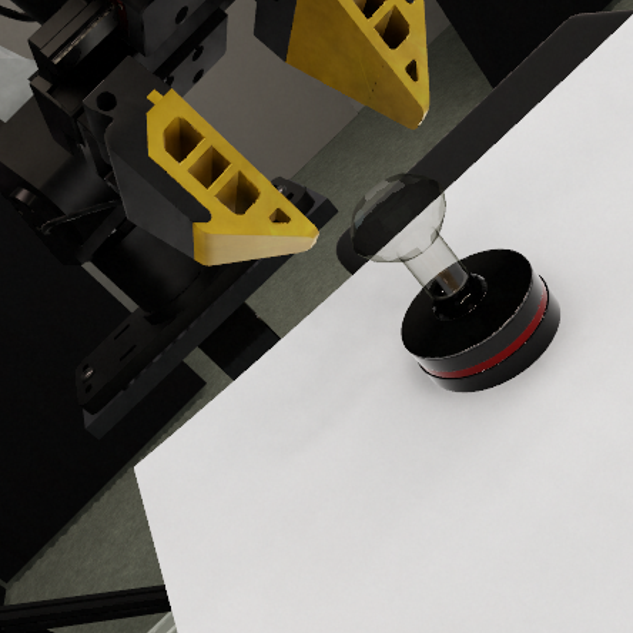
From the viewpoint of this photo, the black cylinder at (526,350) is 0.255 m away.
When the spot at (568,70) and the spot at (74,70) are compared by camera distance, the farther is the spot at (568,70).
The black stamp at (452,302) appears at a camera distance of 0.263 m.
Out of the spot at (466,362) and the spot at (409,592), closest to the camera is the spot at (409,592).
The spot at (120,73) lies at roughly 0.211 m from the camera.
